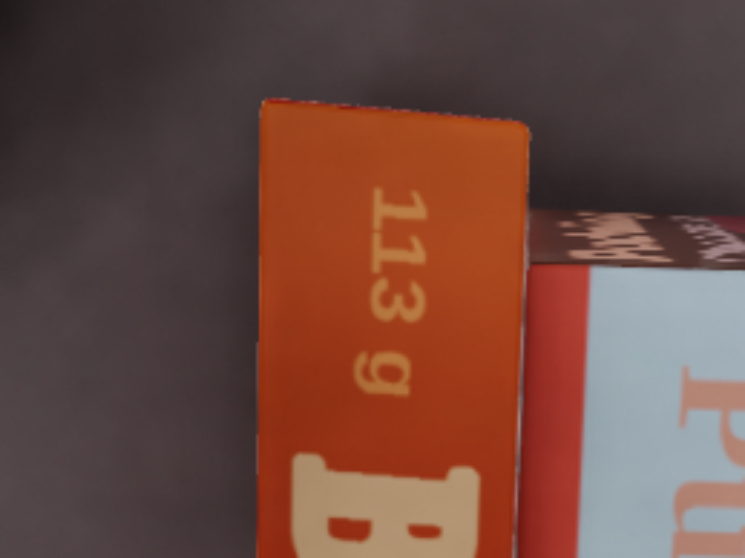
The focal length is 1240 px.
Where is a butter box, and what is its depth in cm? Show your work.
Location: (395, 412)
Edges: (256, 510), (514, 512)
Size in the image = √((514 − 256)² + (512 − 510)²) = 258 px
True size ≈ 2.1 cm
Depth = focal length × true size / size in the image = 1240 × 2.1 / 258 = 10.1 cm
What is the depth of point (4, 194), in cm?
15.2
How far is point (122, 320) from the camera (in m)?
0.155
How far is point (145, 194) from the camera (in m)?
0.152
